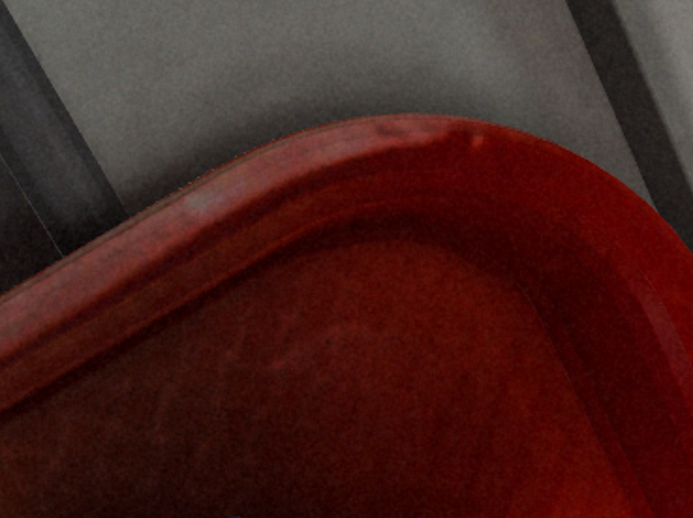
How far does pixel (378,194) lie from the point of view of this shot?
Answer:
3.6 inches
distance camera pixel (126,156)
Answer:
4.1 inches
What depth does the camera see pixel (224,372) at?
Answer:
4.0 inches
